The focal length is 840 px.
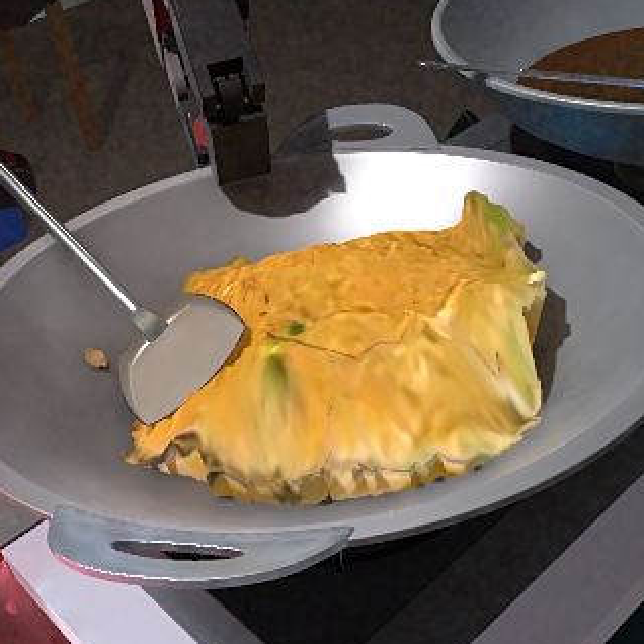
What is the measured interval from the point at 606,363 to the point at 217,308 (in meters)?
0.209

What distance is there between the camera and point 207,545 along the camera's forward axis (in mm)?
291

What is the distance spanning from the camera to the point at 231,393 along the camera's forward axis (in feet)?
1.403

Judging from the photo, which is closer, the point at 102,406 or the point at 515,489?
the point at 515,489

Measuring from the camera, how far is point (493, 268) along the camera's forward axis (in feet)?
1.607

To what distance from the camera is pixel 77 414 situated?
1.494ft

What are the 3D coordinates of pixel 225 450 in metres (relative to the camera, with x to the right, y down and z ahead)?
(-0.048, 0.063, 0.407)

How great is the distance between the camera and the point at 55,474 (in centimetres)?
37.3

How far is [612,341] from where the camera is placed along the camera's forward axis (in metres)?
0.423

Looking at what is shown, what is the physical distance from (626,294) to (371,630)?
0.213m

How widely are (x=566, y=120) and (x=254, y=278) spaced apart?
244 mm

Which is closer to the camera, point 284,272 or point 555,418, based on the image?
point 555,418

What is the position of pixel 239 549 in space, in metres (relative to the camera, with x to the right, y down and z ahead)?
(-0.029, 0.079, 0.285)

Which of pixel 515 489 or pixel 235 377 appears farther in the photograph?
pixel 235 377

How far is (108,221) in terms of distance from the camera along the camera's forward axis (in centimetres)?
56.8

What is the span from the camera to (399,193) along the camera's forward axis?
59.2 cm

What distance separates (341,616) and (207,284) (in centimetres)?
25.5
